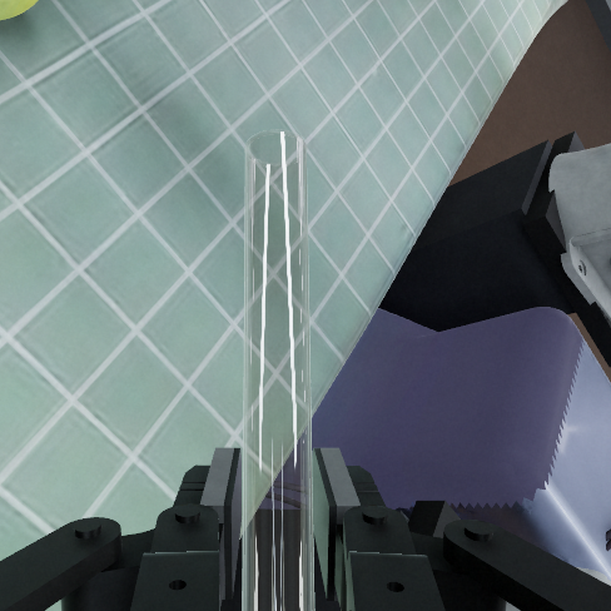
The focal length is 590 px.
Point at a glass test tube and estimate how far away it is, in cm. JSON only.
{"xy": [286, 378], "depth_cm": 15.8}
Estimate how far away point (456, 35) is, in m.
0.562
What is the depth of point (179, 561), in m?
0.091
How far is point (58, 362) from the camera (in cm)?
25.9
